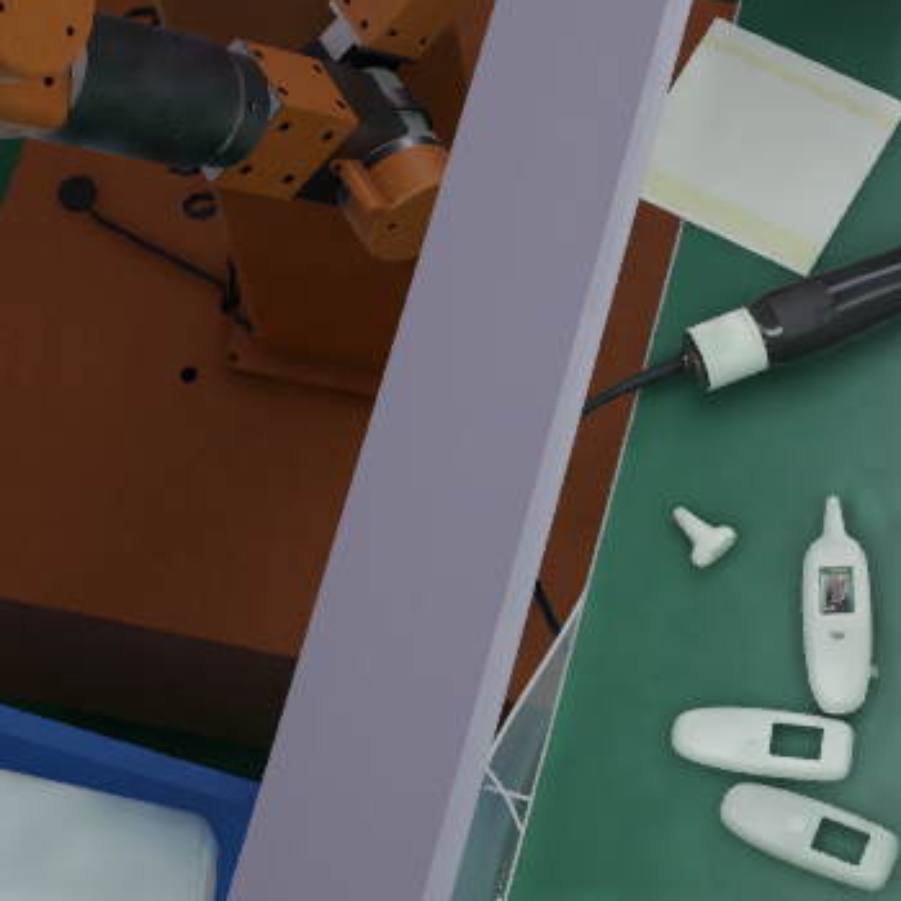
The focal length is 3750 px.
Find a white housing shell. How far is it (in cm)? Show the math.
Position in the image: (752, 809)
Edge pixels: (723, 801), (892, 865)
Apparent size = sqrt((892 - 723)**2 + (865 - 801)**2) = 181 px
Real size ~ 9.2 cm
Distance from the camera = focal length * real size / apparent size = 3750 * 9.2 / 181 = 190.6 cm
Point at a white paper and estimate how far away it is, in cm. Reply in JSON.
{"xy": [778, 122], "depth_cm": 213.3}
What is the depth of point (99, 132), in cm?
178.9
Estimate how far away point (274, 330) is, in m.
2.579
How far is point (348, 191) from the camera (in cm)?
195.3
